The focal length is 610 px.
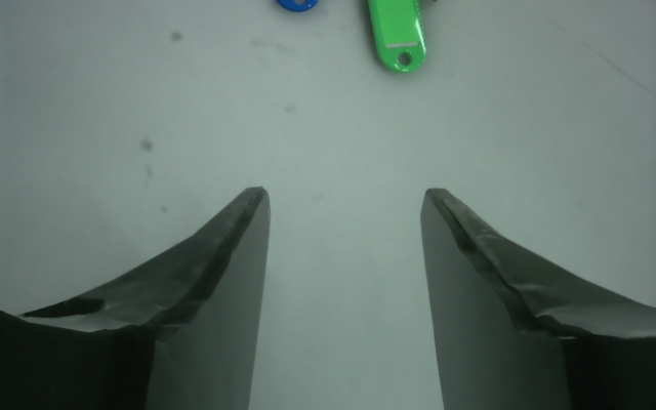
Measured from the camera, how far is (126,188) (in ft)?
0.755

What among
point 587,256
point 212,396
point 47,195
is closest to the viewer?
point 212,396

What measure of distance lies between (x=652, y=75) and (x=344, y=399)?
0.642 ft

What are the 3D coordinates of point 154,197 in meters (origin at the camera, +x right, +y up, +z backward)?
(-0.066, 0.003, -0.231)

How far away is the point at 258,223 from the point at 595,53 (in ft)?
0.674

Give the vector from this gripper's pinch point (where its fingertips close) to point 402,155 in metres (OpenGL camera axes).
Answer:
(0.026, 0.015, -0.107)

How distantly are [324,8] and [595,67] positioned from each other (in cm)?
12.2

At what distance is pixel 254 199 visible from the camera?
13.2cm

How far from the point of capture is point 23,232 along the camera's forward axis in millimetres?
222

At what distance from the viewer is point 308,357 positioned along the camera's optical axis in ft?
0.743

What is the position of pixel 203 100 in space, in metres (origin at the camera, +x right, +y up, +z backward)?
(-0.050, 0.041, -0.241)

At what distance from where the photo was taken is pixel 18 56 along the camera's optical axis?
23.5 centimetres

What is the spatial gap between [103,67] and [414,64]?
0.126 metres

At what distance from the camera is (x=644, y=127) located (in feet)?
0.868

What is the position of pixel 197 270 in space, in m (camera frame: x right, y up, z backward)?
(-0.020, -0.010, -0.091)

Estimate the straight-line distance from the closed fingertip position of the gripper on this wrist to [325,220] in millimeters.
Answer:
98

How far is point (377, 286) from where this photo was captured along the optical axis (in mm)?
235

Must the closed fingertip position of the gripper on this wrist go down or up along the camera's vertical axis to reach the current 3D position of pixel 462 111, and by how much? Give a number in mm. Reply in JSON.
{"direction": "up", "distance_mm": 35}

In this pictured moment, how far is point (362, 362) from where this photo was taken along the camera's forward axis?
229 mm

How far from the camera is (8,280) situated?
0.716 feet

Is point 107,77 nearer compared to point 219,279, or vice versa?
point 219,279

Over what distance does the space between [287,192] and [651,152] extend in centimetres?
15.9

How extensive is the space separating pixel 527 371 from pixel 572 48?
233 mm

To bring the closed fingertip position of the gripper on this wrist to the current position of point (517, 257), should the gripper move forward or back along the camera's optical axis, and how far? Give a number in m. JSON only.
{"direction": "back", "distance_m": 0.046}

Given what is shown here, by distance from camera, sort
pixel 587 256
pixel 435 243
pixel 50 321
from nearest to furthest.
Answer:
1. pixel 50 321
2. pixel 435 243
3. pixel 587 256

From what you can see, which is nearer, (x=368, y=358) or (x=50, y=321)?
(x=50, y=321)

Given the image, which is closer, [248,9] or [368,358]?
[368,358]
